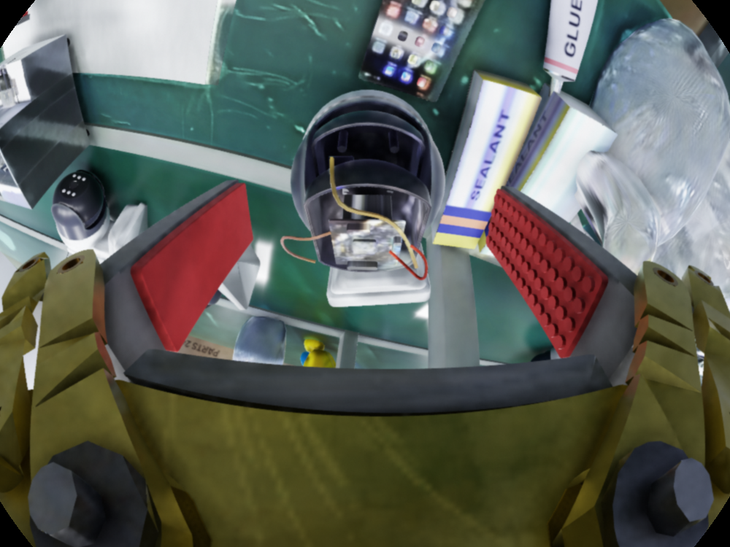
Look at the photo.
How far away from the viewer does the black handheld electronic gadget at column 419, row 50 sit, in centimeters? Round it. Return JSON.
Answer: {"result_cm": 21}
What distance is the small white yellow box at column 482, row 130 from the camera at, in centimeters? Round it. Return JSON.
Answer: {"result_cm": 24}
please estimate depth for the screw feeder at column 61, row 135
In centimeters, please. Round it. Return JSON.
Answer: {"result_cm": 21}
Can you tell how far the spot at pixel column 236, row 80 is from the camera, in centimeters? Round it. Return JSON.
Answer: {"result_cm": 25}
